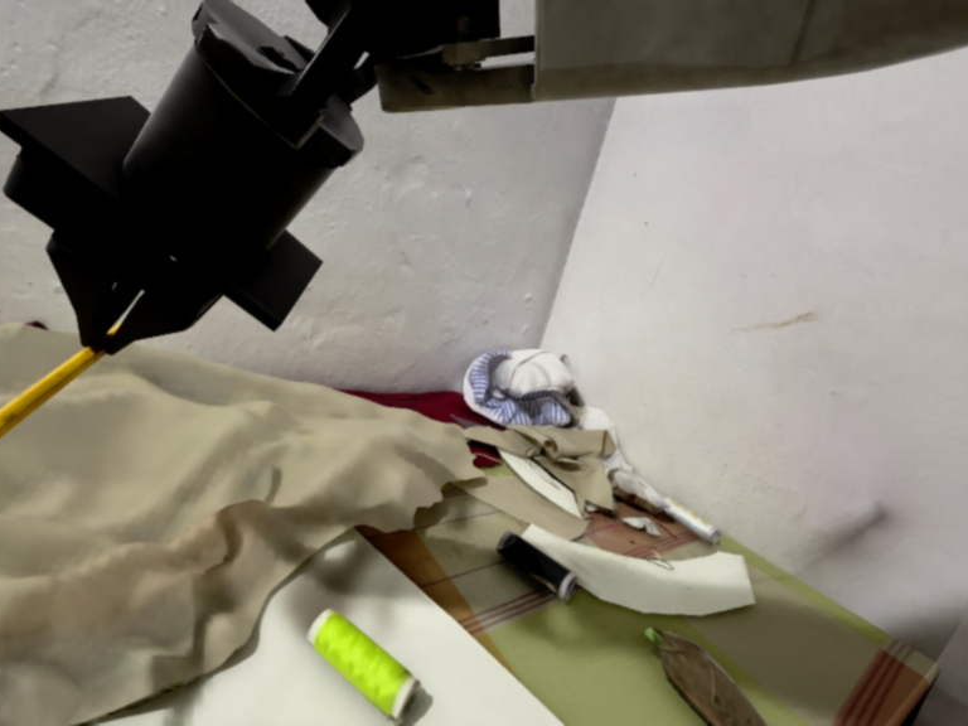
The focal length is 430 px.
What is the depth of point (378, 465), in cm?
36.0
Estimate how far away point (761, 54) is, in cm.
9.9
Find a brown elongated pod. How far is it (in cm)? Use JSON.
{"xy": [687, 658], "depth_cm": 27.4}
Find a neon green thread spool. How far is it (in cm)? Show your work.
Pixel: (395, 693)
Endpoints: (316, 618), (412, 707)
Size in the image = sqrt((412 - 316)^2 + (707 - 618)^2) = 131 px
Actual size: about 6.7 cm
Depth = focal length * actual size / size in the image = 430 * 6.7 / 131 = 22.0 cm
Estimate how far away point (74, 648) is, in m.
0.20
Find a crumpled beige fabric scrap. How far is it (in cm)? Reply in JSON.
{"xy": [576, 448], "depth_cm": 58.3}
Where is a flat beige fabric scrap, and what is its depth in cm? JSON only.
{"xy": [562, 523], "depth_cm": 43.9}
